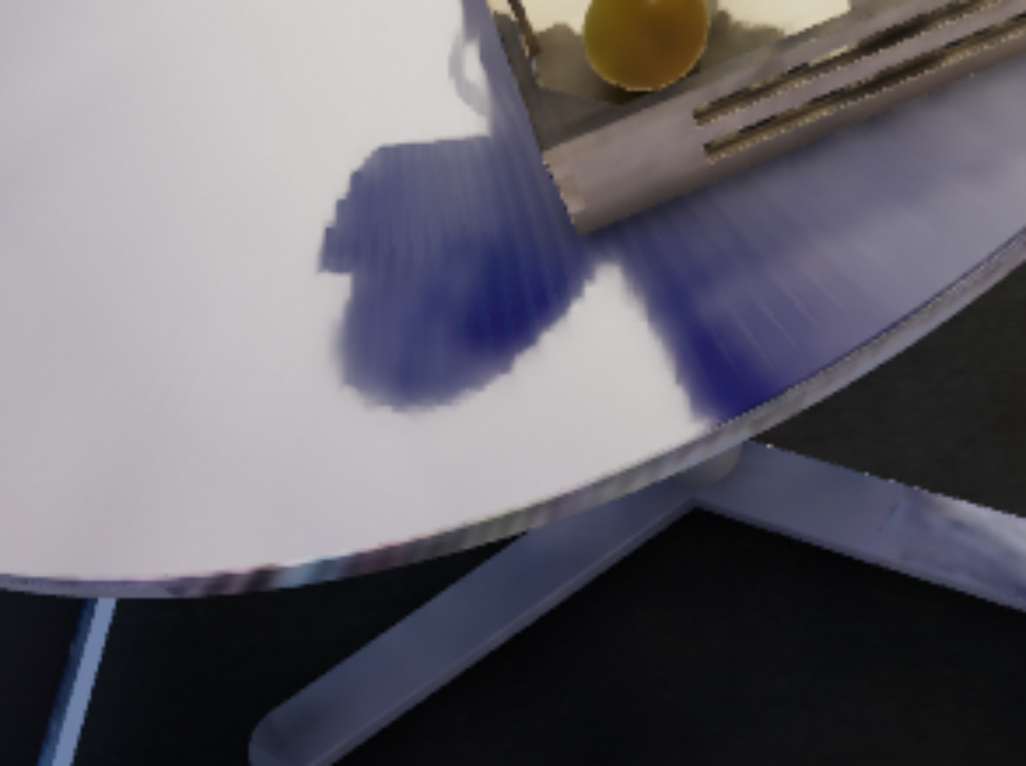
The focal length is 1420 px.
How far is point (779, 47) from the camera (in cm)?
56.7
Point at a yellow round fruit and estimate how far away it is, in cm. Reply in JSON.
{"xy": [642, 26], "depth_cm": 61.2}
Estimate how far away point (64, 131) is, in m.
0.784
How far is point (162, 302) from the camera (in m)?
0.668
